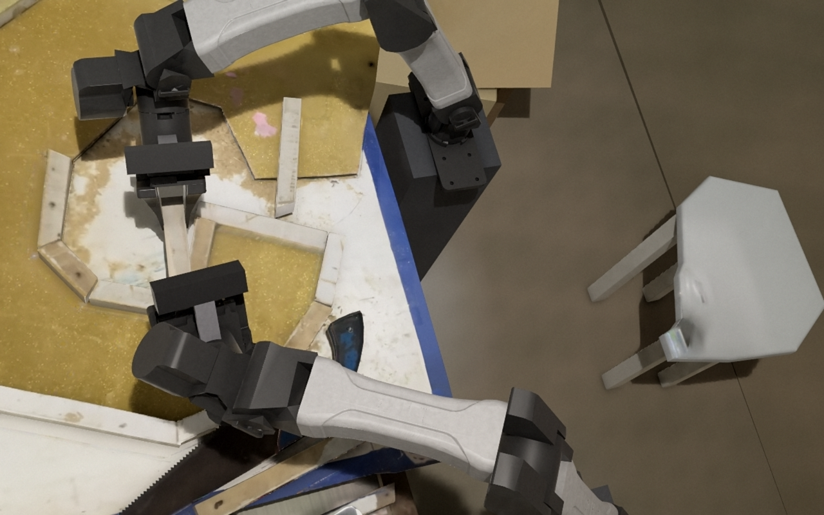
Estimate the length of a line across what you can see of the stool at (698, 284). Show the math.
Real size ≈ 30.0 cm
Edge pixels: (677, 206), (719, 362)
Apparent size = √((719 − 677)² + (362 − 206)²) = 162 px
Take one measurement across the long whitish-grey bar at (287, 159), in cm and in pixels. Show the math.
Real size ≈ 16.6 cm
Edge pixels: (284, 214), (292, 97)
Apparent size = √((292 − 284)² + (214 − 97)²) = 117 px
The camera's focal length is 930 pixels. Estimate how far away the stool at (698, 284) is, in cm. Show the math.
Depth = focal length × real size / apparent size = 930 × 30.0 / 162 = 172.2 cm
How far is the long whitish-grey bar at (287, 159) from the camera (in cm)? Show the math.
Depth = focal length × real size / apparent size = 930 × 16.6 / 117 = 131.9 cm
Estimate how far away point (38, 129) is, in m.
1.22
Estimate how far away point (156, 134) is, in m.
1.04
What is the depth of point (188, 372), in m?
0.84
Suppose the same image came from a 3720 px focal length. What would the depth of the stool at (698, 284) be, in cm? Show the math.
Depth = focal length × real size / apparent size = 3720 × 30.0 / 162 = 688.9 cm
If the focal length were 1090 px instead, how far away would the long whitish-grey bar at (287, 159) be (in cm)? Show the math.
Depth = focal length × real size / apparent size = 1090 × 16.6 / 117 = 154.6 cm
